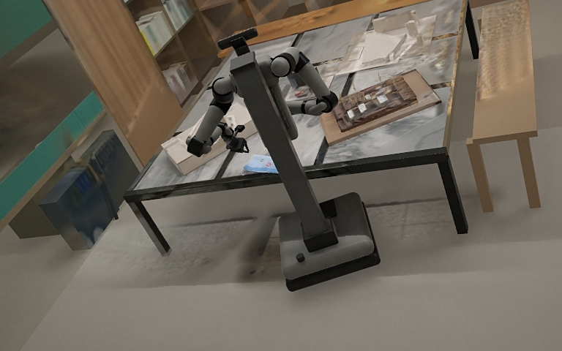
1. Looking at this photo, what's the depth of the point at <171, 147> (m)? No need to be exact.
Approximately 3.6 m
2. Which one is more distant from the lens: the light blue towel at pixel <253, 163> or the white model at pixel <386, 44>?
The white model
3. The brown site model at pixel <410, 89> vs the point at <269, 135>: is the first one farther from the camera? Yes or no?
Yes
4. Taking 2 m as the threshold, is the point at <222, 99> beyond it from the camera? Yes or no?
Yes
5. Distance from camera: which is greater, the point at <400, 21> or the point at <200, 150>?
The point at <400, 21>
6. Guess how far the point at <193, 145> is from the lens. (in m) No need to be exact.
Approximately 2.7 m
7. I'm wondering how far the white model at pixel <386, 44> is from the light blue towel at pixel <253, 163>. (in m) No need to be exact.
Approximately 1.2 m
8. Estimate the camera's range to the point at <278, 127>. (in m) No need to be exact.
Approximately 2.6 m
